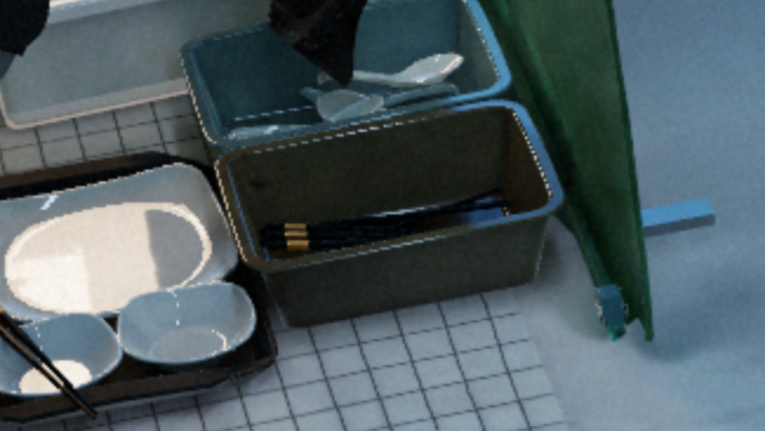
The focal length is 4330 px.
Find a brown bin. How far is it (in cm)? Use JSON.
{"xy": [493, 137], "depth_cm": 418.6}
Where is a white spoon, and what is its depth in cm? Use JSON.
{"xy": [434, 74], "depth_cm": 432.4}
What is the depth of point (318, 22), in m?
4.17
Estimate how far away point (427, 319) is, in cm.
402.3
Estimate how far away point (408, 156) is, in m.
4.17
